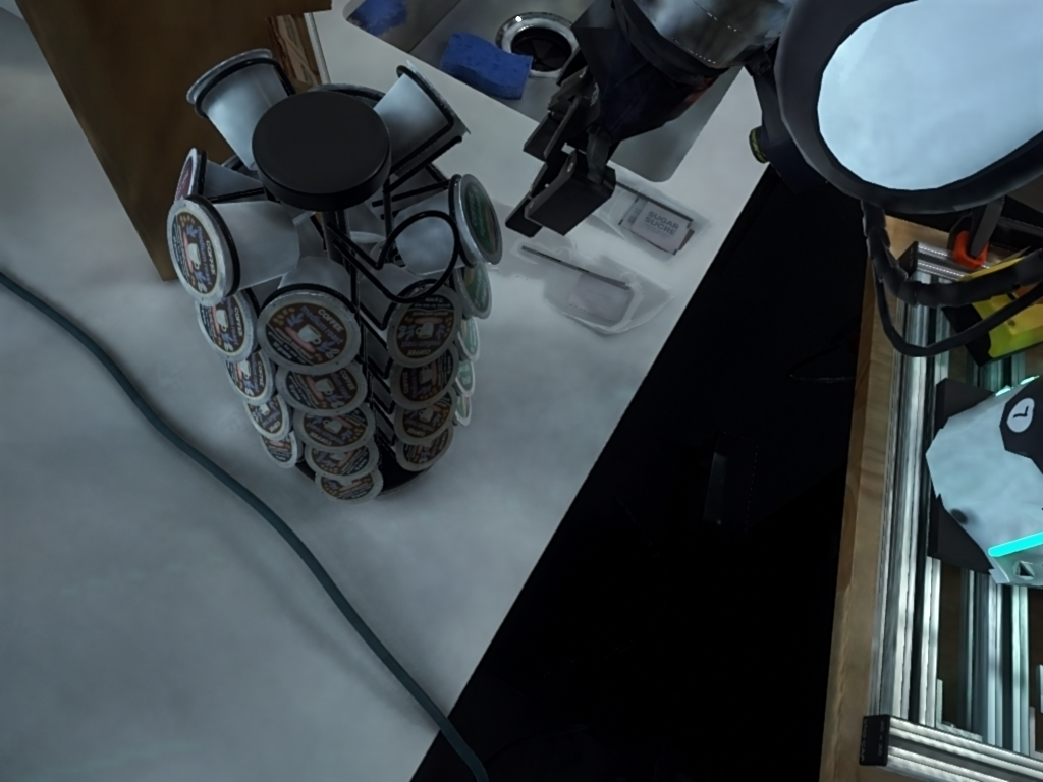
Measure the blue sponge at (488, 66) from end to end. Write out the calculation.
Real size: about 11.6 cm
Opposite edges: (445, 51), (526, 80)
Size in pixels = sqrt((526 - 445)^2 + (80 - 51)^2) = 86 px
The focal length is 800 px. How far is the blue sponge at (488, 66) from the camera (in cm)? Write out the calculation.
Depth = focal length * real size / size in pixels = 800 * 11.6 / 86 = 107.9 cm
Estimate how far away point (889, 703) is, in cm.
62.6
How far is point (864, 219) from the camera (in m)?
0.38
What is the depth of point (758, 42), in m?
0.38
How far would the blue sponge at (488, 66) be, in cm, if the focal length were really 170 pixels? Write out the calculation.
Depth = focal length * real size / size in pixels = 170 * 11.6 / 86 = 22.9 cm
